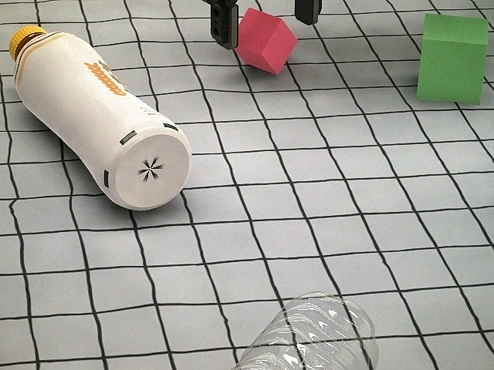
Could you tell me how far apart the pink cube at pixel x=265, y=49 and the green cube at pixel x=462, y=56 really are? 0.15 m
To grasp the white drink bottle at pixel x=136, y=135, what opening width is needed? 0.06 m
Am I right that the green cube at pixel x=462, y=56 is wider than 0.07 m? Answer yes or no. No
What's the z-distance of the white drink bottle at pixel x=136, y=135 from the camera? 1.02 m
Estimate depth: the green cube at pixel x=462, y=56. 1.20 m
